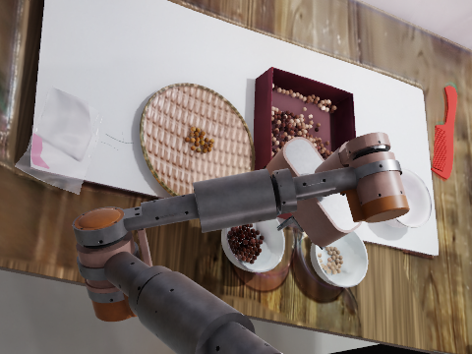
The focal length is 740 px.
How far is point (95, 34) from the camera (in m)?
1.162
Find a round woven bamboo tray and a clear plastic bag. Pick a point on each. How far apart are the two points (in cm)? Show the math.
Round woven bamboo tray: at (163, 143), depth ≈ 116.4 cm
Clear plastic bag: at (69, 146), depth ≈ 107.6 cm
Gap across the image ≈ 13.3 cm
Depth gap = 116.4 − 107.6 = 8.8 cm
Distance = √(gap across the image² + depth gap²) = √(13.3² + 8.8²) = 15.9 cm
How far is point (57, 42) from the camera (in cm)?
112.2
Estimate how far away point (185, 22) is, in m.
1.274
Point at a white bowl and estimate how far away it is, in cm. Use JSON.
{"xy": [349, 242], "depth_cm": 128.2}
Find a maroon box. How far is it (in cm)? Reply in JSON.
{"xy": [338, 134], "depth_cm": 135.9}
